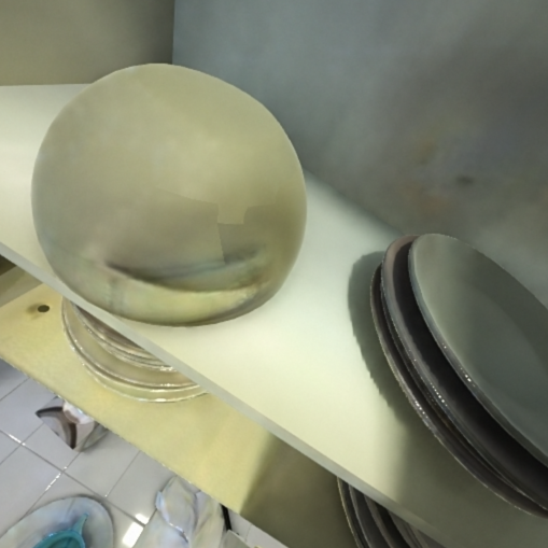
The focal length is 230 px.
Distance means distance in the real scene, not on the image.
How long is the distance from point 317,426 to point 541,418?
0.124m

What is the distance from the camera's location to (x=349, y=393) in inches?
5.62

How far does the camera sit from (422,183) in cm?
23.8

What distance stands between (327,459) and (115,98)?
186 mm

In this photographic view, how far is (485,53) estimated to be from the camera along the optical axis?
0.158 meters

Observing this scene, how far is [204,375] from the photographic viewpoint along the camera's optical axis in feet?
0.408

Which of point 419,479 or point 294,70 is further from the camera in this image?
point 294,70

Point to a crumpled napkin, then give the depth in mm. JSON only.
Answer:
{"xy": [196, 529], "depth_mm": 595}

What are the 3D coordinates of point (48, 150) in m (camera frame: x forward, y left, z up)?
(0.100, 0.089, 0.051)

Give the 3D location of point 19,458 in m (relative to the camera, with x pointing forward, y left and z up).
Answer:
(0.612, 0.541, -0.391)

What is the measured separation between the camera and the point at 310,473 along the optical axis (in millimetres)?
324

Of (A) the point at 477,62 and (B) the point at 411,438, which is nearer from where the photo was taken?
(B) the point at 411,438

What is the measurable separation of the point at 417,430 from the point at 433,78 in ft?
0.920

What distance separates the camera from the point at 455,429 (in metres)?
0.111

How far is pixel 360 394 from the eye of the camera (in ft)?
0.475

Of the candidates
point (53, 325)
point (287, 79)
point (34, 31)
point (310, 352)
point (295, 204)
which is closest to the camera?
point (295, 204)

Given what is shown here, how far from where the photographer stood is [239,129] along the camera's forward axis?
10.1cm
